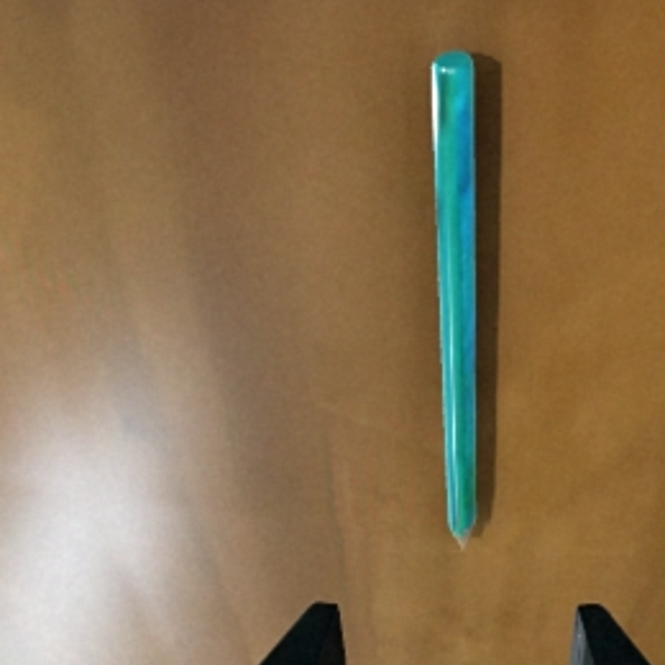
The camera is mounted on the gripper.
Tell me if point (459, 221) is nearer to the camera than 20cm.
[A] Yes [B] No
[A]
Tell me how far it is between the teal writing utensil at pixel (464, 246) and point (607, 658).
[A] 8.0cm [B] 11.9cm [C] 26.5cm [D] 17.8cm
[A]
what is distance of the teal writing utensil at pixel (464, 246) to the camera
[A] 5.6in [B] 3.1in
[A]
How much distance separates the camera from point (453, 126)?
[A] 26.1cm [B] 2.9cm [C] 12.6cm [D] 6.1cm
[C]
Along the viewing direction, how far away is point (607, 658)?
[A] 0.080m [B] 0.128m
[A]
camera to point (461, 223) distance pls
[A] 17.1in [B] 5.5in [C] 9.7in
[B]
